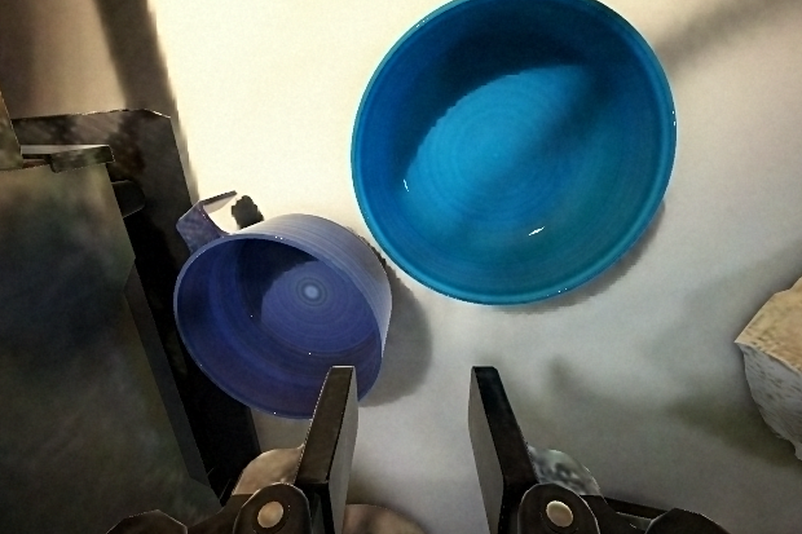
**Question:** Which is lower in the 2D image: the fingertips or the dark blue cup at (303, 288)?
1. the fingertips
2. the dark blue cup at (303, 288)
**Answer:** 1

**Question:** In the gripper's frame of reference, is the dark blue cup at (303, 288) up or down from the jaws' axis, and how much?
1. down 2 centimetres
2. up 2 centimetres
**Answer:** 1

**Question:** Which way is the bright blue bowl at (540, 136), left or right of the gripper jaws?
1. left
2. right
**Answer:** 2

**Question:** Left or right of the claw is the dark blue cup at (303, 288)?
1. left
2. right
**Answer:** 1

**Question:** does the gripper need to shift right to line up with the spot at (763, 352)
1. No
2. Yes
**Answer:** 2

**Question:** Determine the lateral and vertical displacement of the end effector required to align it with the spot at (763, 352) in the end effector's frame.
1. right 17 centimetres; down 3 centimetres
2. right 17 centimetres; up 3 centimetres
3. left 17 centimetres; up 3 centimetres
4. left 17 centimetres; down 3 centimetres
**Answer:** 1

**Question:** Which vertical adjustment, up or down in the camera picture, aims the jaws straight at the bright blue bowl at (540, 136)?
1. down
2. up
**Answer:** 2

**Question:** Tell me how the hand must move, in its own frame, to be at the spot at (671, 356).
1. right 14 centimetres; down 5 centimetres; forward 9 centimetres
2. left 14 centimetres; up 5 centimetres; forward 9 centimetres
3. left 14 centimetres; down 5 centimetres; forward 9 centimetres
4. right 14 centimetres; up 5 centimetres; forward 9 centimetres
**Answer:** 1

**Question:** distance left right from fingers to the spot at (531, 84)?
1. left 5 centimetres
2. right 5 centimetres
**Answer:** 2

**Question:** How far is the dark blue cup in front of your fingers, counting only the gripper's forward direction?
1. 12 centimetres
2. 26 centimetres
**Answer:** 1

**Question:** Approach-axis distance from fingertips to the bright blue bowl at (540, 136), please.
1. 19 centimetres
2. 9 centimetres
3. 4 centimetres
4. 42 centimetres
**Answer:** 2

